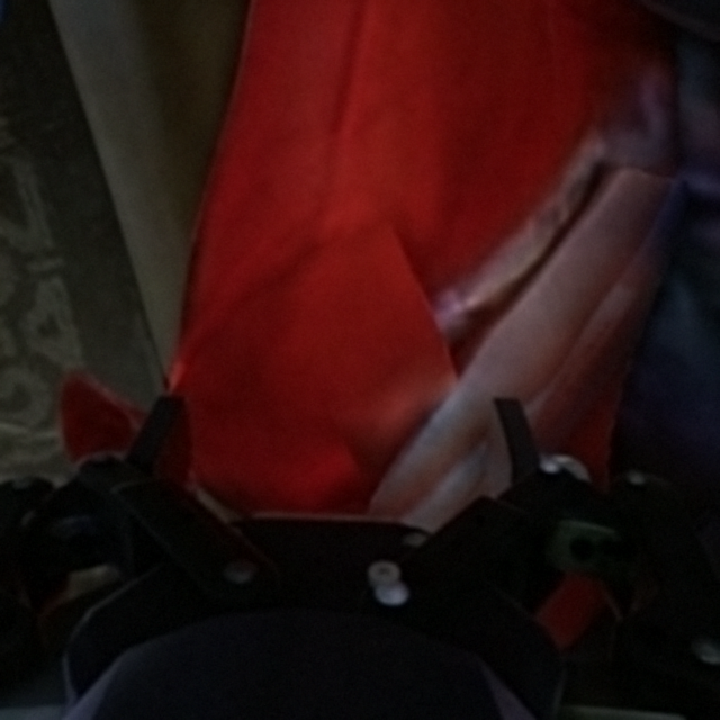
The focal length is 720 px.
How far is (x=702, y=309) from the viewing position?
0.790ft

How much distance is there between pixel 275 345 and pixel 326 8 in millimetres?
96

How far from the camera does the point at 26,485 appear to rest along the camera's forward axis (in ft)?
0.517

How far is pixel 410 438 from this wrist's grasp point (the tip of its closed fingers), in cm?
2.4

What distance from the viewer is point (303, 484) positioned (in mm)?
247

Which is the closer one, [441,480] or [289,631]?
[289,631]

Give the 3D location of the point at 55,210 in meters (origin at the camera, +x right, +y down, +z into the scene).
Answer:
(-0.259, -0.127, 0.617)

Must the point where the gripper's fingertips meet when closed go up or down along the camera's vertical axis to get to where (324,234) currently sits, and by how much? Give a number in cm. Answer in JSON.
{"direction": "up", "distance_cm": 5.5}

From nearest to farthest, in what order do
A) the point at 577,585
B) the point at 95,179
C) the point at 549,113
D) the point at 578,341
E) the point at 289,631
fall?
1. the point at 289,631
2. the point at 549,113
3. the point at 578,341
4. the point at 577,585
5. the point at 95,179

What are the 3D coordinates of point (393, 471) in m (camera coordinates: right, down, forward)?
(0.010, 0.033, 0.213)

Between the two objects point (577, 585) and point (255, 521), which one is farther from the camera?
point (577, 585)

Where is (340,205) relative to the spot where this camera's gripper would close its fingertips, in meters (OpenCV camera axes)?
(0.000, -0.062, -0.010)

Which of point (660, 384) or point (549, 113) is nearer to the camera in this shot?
point (549, 113)

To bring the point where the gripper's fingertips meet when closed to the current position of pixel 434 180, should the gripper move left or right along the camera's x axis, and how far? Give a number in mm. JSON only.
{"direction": "right", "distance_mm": 27}

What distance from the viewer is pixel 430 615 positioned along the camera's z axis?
122mm

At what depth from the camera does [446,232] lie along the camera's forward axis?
0.691 ft

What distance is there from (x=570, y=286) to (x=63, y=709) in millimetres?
172

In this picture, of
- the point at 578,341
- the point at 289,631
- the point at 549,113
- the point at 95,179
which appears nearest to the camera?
the point at 289,631

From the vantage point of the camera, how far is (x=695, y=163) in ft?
0.737

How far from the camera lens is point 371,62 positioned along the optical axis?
19.5cm

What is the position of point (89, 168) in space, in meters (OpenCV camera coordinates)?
(-0.231, -0.164, 0.617)

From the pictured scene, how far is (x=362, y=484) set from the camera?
0.241 meters

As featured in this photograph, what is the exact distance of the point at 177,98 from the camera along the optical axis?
0.226 meters

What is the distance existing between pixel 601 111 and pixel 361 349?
10.0cm

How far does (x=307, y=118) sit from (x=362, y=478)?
114 millimetres

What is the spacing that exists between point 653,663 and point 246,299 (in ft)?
0.520

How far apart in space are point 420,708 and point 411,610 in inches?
1.61
